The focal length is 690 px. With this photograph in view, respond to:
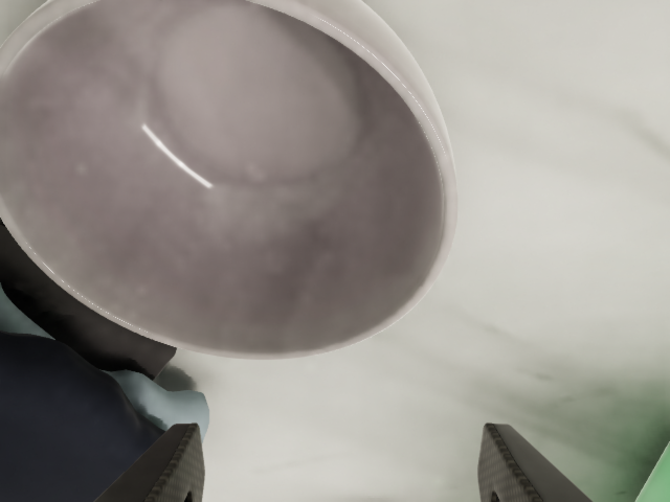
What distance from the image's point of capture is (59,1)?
13.3 cm

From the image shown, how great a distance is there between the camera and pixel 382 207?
0.205 metres

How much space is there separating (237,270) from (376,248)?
47 mm

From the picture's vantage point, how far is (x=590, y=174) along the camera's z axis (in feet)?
0.702

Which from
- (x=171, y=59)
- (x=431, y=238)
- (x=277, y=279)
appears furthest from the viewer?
(x=277, y=279)

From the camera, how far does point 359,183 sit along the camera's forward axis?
21.1 cm

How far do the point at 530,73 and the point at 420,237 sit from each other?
0.186 ft

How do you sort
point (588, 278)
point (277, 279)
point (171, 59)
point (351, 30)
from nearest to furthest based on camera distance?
point (351, 30)
point (171, 59)
point (277, 279)
point (588, 278)

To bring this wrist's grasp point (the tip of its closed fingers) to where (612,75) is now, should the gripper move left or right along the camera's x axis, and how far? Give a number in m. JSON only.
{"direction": "right", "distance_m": 0.076}

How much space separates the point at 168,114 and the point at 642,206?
15.2 cm

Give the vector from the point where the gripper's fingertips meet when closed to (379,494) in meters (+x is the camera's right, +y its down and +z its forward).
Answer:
(0.023, 0.093, 0.240)

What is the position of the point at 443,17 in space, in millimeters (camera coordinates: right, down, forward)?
(29, -63, 185)

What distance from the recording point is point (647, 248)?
9.13 inches

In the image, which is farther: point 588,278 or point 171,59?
point 588,278

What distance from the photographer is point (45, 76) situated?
172 millimetres

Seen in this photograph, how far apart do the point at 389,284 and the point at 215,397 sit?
0.521 ft

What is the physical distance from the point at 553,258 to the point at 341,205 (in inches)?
3.12

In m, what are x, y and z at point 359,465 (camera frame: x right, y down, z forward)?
(0.012, 0.109, 0.350)

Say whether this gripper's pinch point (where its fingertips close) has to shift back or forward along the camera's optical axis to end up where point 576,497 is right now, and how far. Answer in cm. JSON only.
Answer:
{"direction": "back", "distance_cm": 3.1}

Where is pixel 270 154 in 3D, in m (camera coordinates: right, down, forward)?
(-0.020, -0.030, 0.217)

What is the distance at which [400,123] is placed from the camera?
0.623 ft

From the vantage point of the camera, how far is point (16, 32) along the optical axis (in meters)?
0.138

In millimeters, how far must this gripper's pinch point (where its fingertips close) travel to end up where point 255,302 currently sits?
94

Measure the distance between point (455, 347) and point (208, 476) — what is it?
17.3cm

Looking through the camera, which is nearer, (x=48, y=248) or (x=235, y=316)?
(x=48, y=248)

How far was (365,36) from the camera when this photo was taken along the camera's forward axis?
0.134 metres

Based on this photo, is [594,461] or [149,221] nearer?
[149,221]
